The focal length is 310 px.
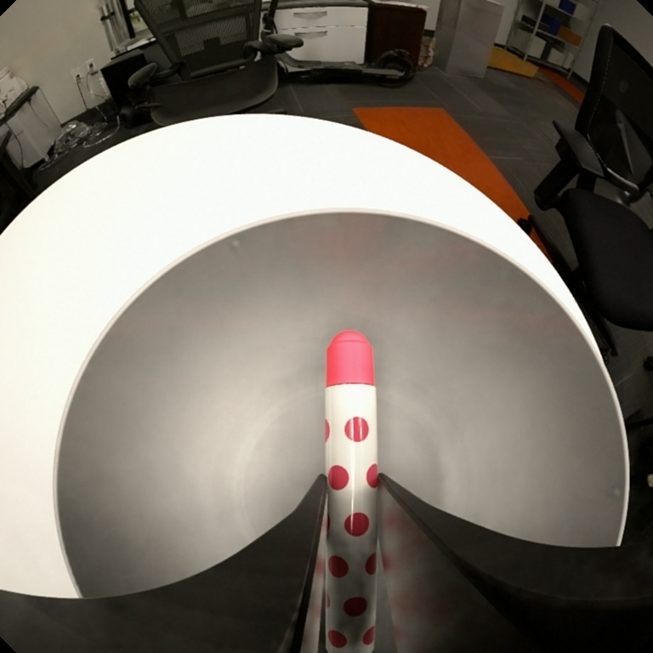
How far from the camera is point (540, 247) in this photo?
108.8 centimetres

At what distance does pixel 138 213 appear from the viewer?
0.592 feet

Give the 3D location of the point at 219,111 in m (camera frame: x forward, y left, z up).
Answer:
(0.805, 0.349, 0.702)

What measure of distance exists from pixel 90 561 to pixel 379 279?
138 millimetres

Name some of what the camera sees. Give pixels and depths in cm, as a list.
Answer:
- office chair (604, 225): 55.3 cm
- polka dot tube (341, 543): 8.0 cm

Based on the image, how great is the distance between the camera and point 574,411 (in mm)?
80

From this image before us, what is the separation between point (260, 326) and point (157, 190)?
156 millimetres

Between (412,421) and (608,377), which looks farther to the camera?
(412,421)

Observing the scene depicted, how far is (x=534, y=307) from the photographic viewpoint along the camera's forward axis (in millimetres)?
85

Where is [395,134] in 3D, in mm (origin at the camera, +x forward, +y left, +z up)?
(1353, -355, 981)

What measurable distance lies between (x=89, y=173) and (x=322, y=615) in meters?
0.363

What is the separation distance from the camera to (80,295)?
156mm

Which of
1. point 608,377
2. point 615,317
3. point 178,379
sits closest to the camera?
point 608,377

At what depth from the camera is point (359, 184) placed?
0.608 feet

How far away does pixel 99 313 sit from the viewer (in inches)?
5.96

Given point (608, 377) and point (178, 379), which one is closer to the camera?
point (608, 377)

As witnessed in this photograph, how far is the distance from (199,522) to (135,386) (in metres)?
0.062

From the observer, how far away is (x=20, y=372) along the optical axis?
5.33 inches
